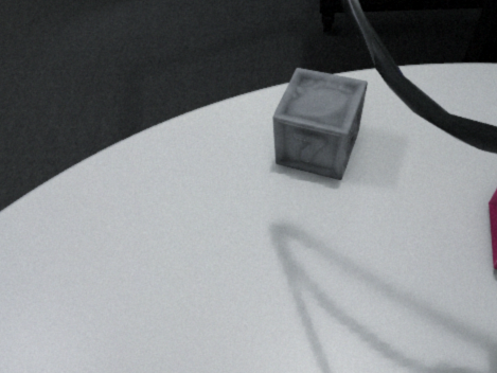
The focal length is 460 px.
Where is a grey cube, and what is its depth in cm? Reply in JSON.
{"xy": [331, 118], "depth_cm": 31.7}
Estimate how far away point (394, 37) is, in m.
1.524
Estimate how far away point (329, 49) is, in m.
1.532
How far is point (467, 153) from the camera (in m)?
0.352
